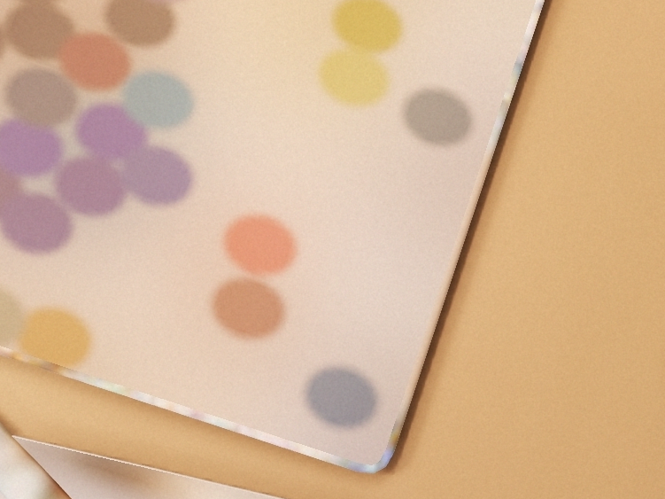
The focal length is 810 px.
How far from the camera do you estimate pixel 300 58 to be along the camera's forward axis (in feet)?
0.574

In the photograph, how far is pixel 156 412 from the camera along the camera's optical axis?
0.569 ft

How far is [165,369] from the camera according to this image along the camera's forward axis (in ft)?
0.554

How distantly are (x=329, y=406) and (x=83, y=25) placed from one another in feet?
0.315

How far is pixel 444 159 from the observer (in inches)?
6.80

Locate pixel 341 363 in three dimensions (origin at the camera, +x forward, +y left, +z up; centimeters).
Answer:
(16.9, -0.2, -2.4)

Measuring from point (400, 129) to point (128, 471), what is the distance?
9.1 centimetres

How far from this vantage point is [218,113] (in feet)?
0.571

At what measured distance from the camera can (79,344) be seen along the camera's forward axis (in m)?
0.170

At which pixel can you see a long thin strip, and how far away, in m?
[34, 495], 0.169 m

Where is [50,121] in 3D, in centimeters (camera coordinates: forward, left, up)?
(17.4, 5.9, 2.7)

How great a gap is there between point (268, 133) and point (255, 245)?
2.4cm

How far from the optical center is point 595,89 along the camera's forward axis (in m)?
0.179

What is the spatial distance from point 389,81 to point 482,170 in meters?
0.028

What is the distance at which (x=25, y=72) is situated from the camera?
0.575 ft
